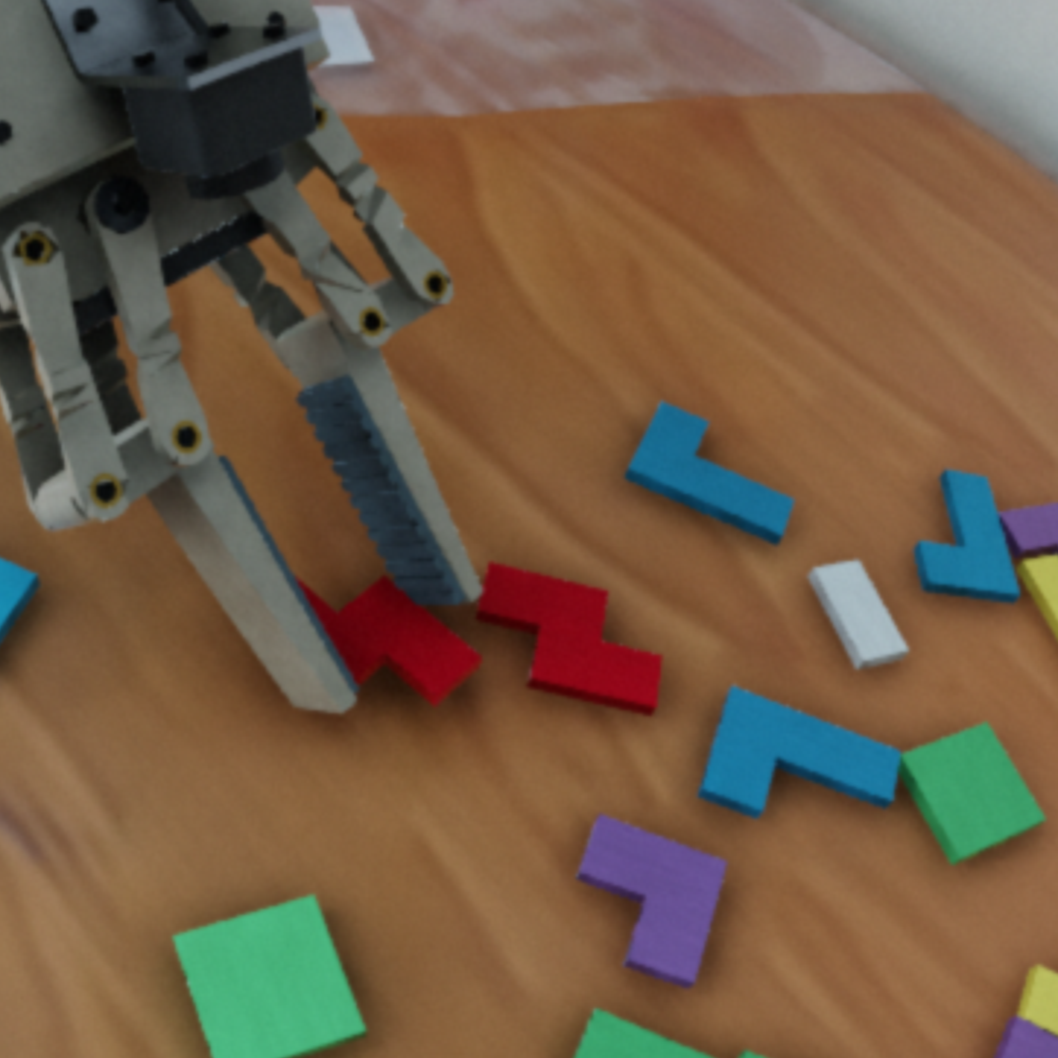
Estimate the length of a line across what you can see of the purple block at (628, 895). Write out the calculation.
Real size ~ 3.0 cm
Endpoints: (576, 878), (709, 922)
Size in pixels = sqrt((709 - 576)**2 + (922 - 878)**2) = 140 px
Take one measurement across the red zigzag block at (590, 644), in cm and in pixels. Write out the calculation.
Real size ~ 4.4 cm
Endpoints: (477, 617), (660, 661)
Size in pixels = sqrt((660 - 477)**2 + (661 - 617)**2) = 188 px
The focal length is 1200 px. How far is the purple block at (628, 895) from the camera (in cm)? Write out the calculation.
Depth = focal length * real size / size in pixels = 1200 * 3.0 / 140 = 25.7 cm
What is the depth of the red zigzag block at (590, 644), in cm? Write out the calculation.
Depth = focal length * real size / size in pixels = 1200 * 4.4 / 188 = 28.1 cm
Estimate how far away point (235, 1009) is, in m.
0.21
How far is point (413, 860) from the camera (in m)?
0.24
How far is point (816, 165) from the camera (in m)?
0.44
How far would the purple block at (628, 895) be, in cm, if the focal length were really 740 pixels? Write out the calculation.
Depth = focal length * real size / size in pixels = 740 * 3.0 / 140 = 15.9 cm
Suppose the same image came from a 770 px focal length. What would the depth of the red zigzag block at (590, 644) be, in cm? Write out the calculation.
Depth = focal length * real size / size in pixels = 770 * 4.4 / 188 = 18.0 cm
